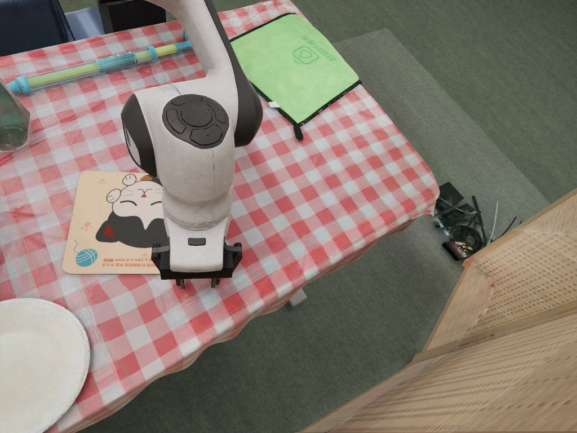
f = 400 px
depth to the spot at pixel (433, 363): 113.7cm
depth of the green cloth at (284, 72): 96.1cm
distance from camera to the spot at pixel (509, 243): 138.1cm
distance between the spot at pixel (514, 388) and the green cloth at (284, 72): 78.2cm
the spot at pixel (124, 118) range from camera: 47.1cm
